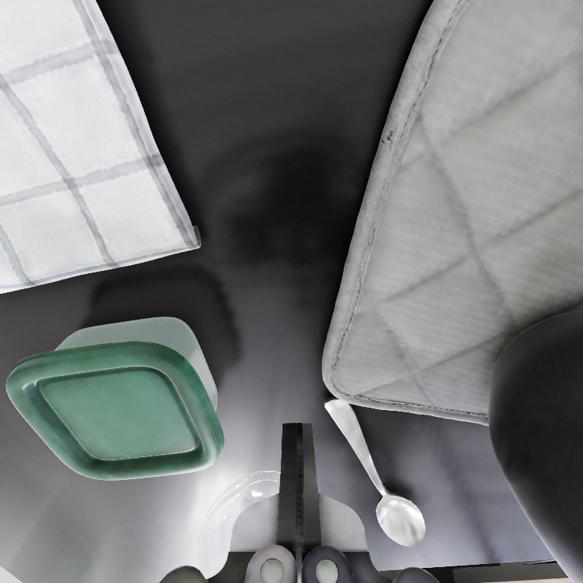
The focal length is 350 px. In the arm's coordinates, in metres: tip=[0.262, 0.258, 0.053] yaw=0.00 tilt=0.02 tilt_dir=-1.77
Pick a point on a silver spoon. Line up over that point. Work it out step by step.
Silver spoon: at (392, 512)
Going straight down, the gripper lands at: (295, 321)
Offset right in the picture ≈ 0.079 m
Offset up in the picture ≈ -0.186 m
Picture right, in the arm's axes = (cos(yaw), sin(yaw)) = (cos(0.00), sin(0.00)) = (1.000, 0.000)
Picture up, in the arm's axes = (-sin(yaw), cos(yaw)) = (0.000, 1.000)
Move = offset right × picture right + offset up × picture up = 0.079 × (1.000, 0.000) + (-0.186) × (0.000, 1.000) = (0.079, -0.186) m
New position = tip + move = (0.262, 0.258) + (0.079, -0.186) = (0.341, 0.072) m
Length of the move = √(0.079² + (-0.186)²) = 0.202 m
Already lined up (within 0.02 m)? 0.202 ≥ 0.02, so no
